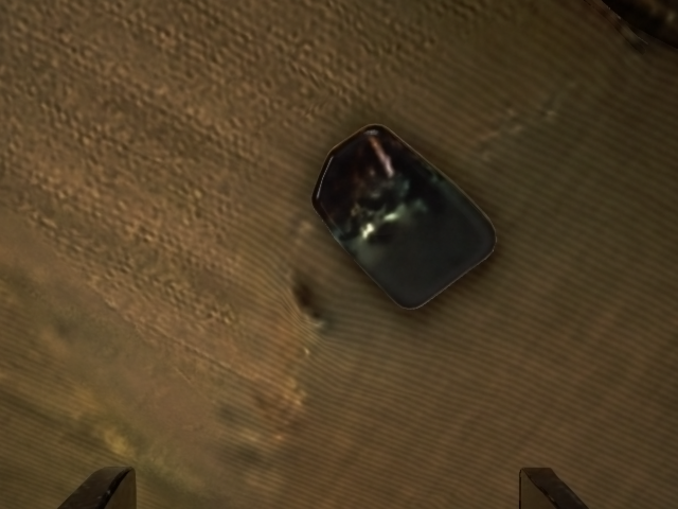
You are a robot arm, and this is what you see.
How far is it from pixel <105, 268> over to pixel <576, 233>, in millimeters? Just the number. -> 211
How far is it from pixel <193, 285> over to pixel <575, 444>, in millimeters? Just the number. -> 204
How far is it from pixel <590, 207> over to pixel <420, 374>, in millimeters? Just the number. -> 108
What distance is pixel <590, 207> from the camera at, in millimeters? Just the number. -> 248
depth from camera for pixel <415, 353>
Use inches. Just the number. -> 10.9
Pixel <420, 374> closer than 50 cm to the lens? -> Yes
